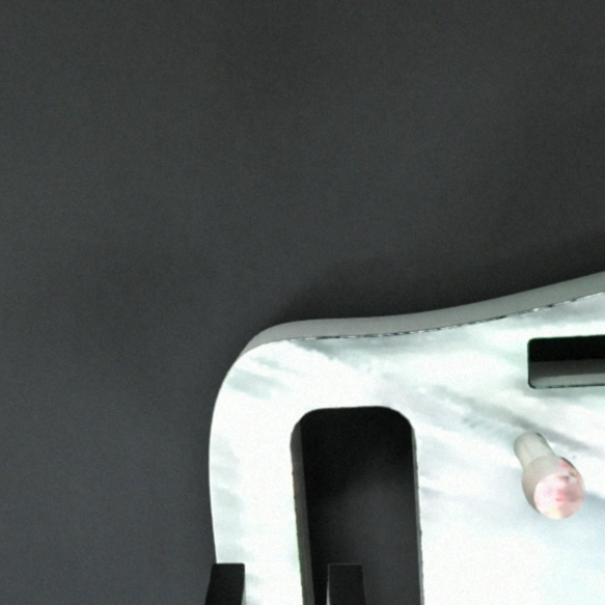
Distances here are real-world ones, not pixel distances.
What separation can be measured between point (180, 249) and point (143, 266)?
1.0cm

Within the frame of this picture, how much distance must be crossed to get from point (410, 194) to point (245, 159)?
0.040 m

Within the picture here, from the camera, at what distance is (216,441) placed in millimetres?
167

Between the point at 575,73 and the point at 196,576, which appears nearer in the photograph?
the point at 575,73

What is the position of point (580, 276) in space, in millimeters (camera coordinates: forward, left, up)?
(174, -66, 6)

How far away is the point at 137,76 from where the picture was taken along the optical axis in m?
0.175

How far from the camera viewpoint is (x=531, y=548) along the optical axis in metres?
0.165

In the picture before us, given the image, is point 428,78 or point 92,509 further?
point 92,509

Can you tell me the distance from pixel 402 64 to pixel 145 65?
0.199ft

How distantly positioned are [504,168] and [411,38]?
37 mm

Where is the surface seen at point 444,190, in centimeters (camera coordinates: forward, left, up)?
(17.3, -3.4, 2.6)

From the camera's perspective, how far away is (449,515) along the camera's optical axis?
0.165 meters

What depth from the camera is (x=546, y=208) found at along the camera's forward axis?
0.172m

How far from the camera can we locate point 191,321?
0.606ft

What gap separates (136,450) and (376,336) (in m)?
0.075

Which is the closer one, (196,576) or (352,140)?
(352,140)

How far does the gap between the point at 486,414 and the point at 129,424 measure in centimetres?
9.1

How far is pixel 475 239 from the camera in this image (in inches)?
6.88

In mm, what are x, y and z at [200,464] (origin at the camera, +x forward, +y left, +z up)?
(191, 27, -42)

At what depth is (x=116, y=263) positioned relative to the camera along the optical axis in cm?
18.4

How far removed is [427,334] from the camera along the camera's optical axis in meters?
0.159
